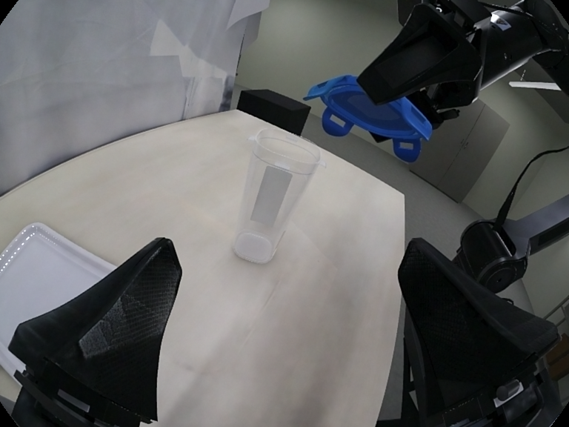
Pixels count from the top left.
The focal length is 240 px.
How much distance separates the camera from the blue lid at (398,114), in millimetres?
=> 146
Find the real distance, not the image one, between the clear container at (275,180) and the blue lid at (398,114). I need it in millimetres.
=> 132
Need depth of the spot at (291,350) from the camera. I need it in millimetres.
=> 240
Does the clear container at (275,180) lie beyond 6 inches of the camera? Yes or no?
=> Yes.
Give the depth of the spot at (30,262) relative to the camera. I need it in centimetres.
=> 18
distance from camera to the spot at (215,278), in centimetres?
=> 28
